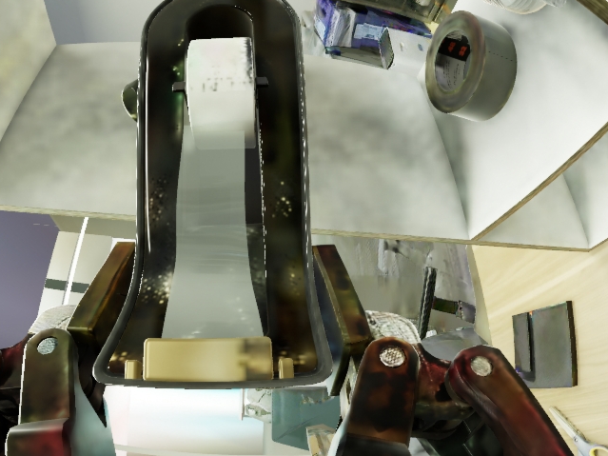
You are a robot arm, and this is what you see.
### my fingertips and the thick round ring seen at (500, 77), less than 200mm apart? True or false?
False

